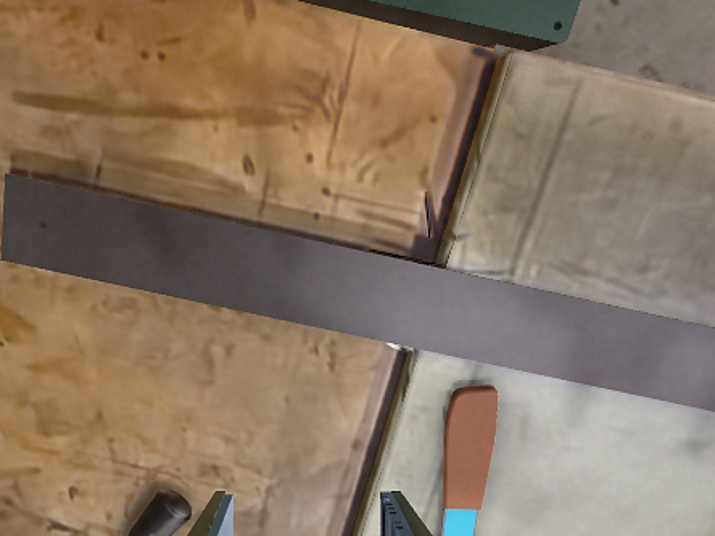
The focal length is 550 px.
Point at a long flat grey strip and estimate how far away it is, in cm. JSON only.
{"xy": [519, 342], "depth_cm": 30.7}
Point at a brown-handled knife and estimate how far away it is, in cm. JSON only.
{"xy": [479, 406], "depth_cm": 31.3}
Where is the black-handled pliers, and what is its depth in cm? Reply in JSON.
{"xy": [165, 506], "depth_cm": 35.4}
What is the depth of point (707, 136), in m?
0.274
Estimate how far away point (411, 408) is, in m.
0.325
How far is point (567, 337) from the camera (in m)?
0.306
